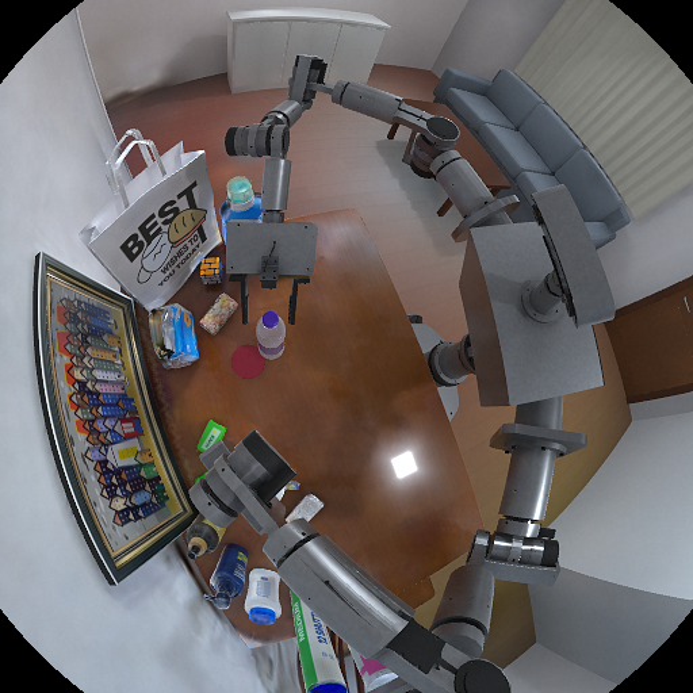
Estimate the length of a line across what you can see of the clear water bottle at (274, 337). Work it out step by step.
Physical span ~ 5.7 cm
Opposite edges: (257, 337), (285, 337)
Apparent span = 285 - 257 = 28 px
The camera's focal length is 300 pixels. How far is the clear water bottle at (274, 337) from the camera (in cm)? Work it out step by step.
Depth = focal length * physical span / apparent span = 300 * 5.7 / 28 = 61.1 cm
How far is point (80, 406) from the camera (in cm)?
39.1
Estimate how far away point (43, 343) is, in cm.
32.2
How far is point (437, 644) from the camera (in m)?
0.13
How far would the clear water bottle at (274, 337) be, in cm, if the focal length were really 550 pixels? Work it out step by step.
Depth = focal length * physical span / apparent span = 550 * 5.7 / 28 = 112.0 cm
